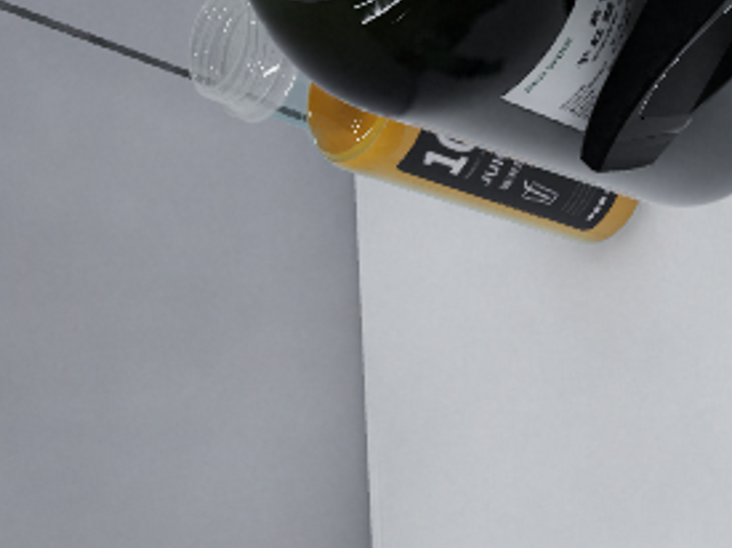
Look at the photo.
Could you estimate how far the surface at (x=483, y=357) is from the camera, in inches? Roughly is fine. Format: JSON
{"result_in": 20}
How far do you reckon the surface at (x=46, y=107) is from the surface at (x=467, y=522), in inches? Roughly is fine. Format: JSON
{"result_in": 10}
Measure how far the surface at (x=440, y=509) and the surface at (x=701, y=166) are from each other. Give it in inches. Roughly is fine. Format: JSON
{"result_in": 11}
